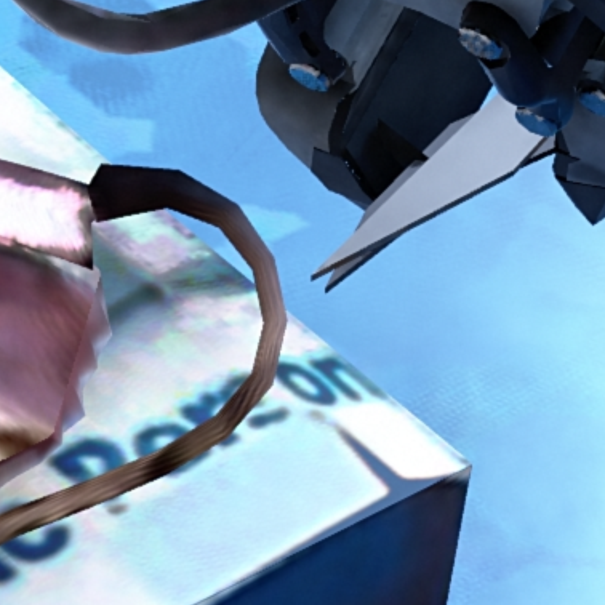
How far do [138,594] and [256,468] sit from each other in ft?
0.11

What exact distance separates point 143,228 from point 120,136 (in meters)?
0.22

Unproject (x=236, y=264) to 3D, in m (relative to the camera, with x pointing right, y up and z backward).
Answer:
(-0.014, 0.008, -0.737)

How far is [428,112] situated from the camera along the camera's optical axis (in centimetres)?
64.0

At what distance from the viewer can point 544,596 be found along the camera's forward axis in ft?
2.19

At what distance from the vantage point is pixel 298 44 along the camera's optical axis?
0.61 meters

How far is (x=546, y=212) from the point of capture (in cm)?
75.5

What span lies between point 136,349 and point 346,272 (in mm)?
83

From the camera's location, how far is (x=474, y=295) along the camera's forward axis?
2.405 feet

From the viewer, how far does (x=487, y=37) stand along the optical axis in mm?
565

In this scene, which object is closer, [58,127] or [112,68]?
[58,127]

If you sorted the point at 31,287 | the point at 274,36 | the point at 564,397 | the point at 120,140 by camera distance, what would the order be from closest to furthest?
the point at 31,287 → the point at 274,36 → the point at 564,397 → the point at 120,140

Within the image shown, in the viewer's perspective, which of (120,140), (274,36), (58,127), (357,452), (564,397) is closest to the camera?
(357,452)

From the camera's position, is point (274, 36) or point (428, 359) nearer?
point (274, 36)

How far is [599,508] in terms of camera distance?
685 mm

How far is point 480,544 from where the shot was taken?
2.218 feet

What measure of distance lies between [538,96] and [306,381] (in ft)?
0.25

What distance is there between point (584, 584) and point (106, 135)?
167mm

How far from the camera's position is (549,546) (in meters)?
0.68

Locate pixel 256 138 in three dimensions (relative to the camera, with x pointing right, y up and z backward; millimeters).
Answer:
(-10, 36, -771)

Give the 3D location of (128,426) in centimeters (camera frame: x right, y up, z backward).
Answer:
(-2.6, -1.8, -51.9)

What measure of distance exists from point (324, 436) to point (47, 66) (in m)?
0.28

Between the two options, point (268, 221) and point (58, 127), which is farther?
point (268, 221)
